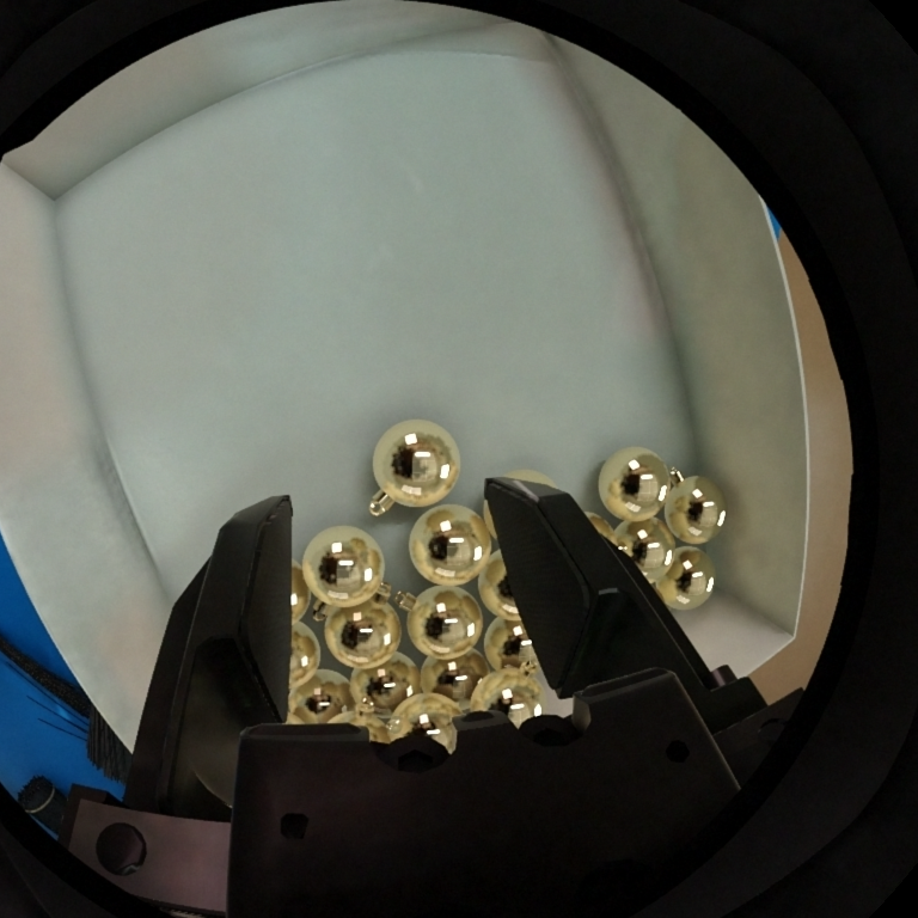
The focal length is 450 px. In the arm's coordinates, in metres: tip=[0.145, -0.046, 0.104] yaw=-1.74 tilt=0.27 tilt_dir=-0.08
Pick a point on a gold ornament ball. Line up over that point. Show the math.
Gold ornament ball: pixel (428, 457)
Going straight down, the gripper lands at: (384, 459)
Gap right in the picture ≈ 0.015 m
Gap up in the picture ≈ 0.002 m
Picture right, in the arm's axes = (cos(yaw), sin(yaw)) = (cos(-1.74), sin(-1.74)) = (-0.168, -0.986)
Picture up, in the arm's axes = (-sin(yaw), cos(yaw)) = (0.986, -0.168)
Move = gap right × picture right + gap up × picture up = 0.015 × (-0.168, -0.986) + 0.002 × (0.986, -0.168) = (-0.001, -0.015) m
New position = tip + move = (0.145, -0.046) + (-0.001, -0.015) = (0.144, -0.061) m
Length of the move = √((-0.001)² + (-0.015)²) = 0.015 m
Already lined up (within 0.02 m)? 0.015 < 0.02, so yes
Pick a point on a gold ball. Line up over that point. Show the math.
Gold ball: pixel (628, 469)
Going straight down, the gripper lands at: (384, 459)
Gap right in the picture ≈ 0.094 m
Gap up in the picture ≈ -0.009 m
Picture right, in the arm's axes = (cos(yaw), sin(yaw)) = (cos(-1.74), sin(-1.74)) = (-0.168, -0.986)
Picture up, in the arm's axes = (-sin(yaw), cos(yaw)) = (0.986, -0.168)
Move = gap right × picture right + gap up × picture up = 0.094 × (-0.168, -0.986) + (-0.009) × (0.986, -0.168) = (-0.025, -0.091) m
New position = tip + move = (0.145, -0.046) + (-0.025, -0.091) = (0.120, -0.137) m
Length of the move = √((-0.025)² + (-0.091)²) = 0.094 m
Already lined up (within 0.02 m)? 0.094 ≥ 0.02, so no
